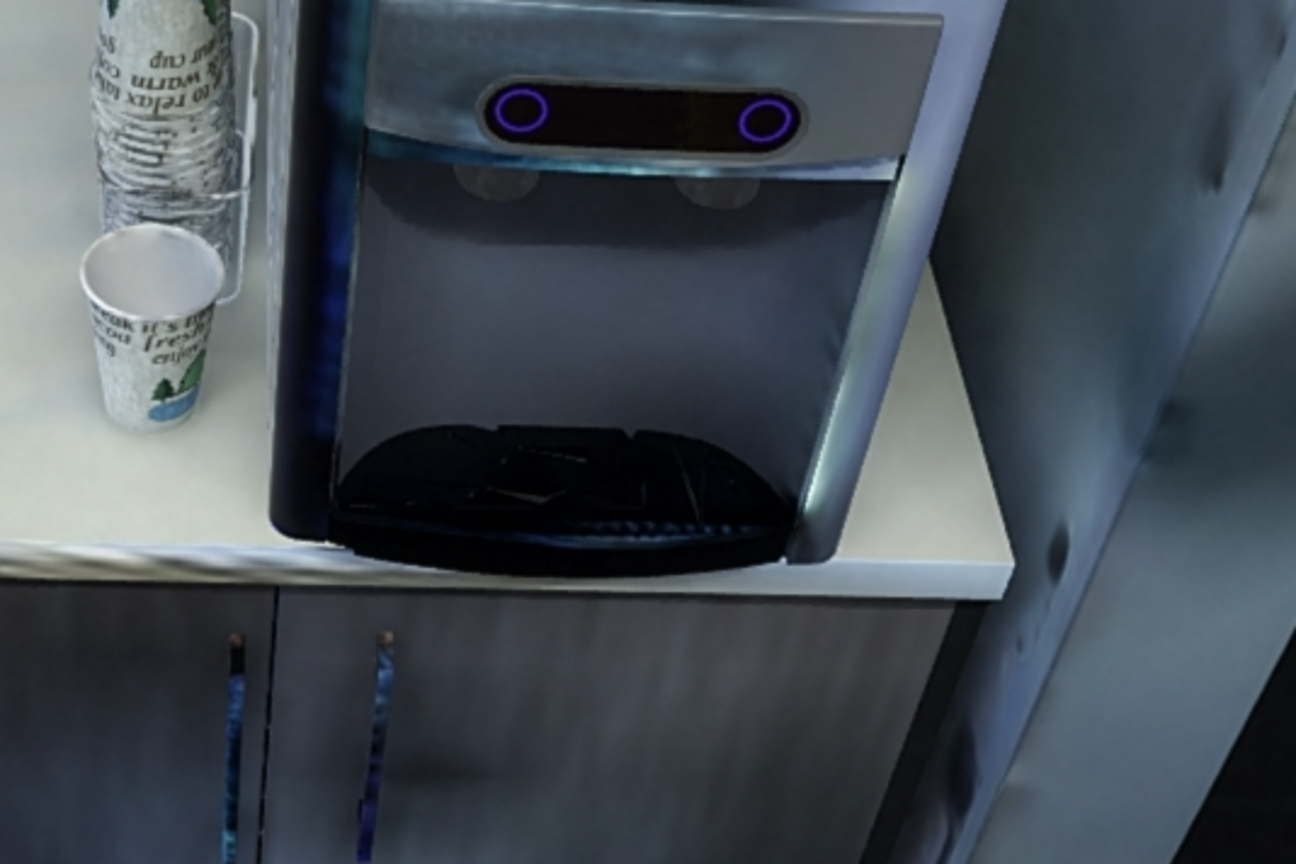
Is the breadth of the upright paper cup near (141, 321) smaller than 0.1 feet? (yes/no)
no

